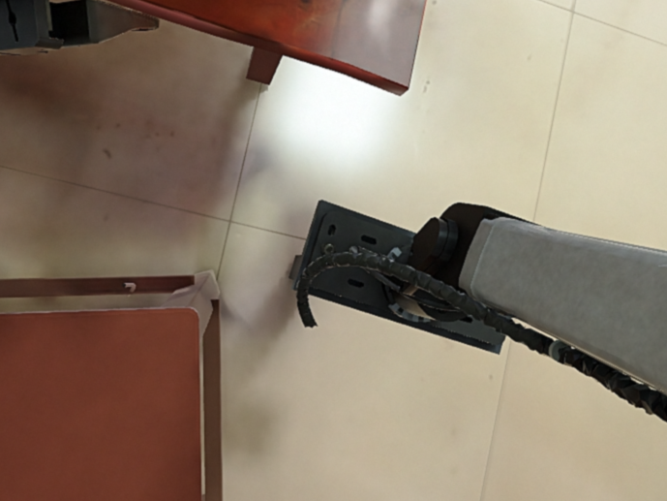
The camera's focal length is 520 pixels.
<question>Is the gap between the camera and point <526, 494> smaller than 230 cm? Answer yes or no.</question>
<answer>Yes</answer>
<question>How much distance separates the camera from point <403, 375> (cm)?</question>
<answer>101.2 cm</answer>
<question>For this image, is the camera closer to point <568, 288> or not, when compared with point <527, 376>? Answer yes or no.</question>
<answer>Yes</answer>
<question>Camera distance of point <170, 439> (cm)?</question>
<answer>55.0 cm</answer>
<question>Please report the distance between the lens and point <5, 486>. (in cm)</question>
<answer>50.9 cm</answer>
